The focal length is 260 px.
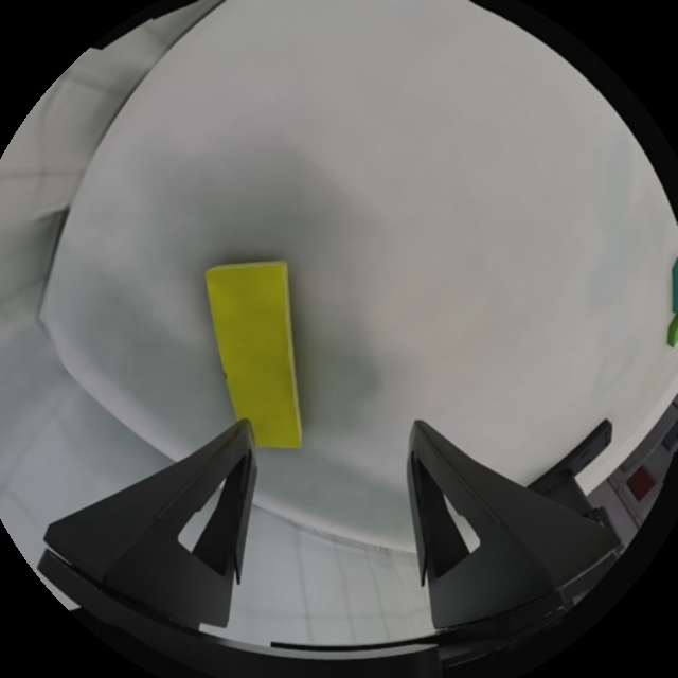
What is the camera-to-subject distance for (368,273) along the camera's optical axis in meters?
0.11

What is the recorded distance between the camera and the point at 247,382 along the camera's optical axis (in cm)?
11.4

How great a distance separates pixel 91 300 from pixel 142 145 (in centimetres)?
8.9

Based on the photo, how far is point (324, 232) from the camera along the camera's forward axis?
0.323ft

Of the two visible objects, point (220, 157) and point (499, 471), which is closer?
point (220, 157)

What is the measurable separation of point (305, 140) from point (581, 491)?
36.9cm

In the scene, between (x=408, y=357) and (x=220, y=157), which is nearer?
(x=220, y=157)

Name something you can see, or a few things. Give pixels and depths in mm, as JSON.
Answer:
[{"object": "yellow block", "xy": [242, 303], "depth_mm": 97}]

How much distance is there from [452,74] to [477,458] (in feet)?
0.77

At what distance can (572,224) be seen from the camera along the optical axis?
93 millimetres

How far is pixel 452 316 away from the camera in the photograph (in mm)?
116

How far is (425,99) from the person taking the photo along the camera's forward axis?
0.07m

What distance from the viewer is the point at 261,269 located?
0.301ft

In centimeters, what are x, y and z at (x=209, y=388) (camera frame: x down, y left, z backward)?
(2.7, 7.0, -13.0)

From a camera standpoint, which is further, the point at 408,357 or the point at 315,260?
the point at 408,357

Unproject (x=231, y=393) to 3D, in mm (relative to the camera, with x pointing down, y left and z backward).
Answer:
(26, 51, -116)

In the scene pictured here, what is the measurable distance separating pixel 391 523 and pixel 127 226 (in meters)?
0.30

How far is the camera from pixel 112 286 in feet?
0.33
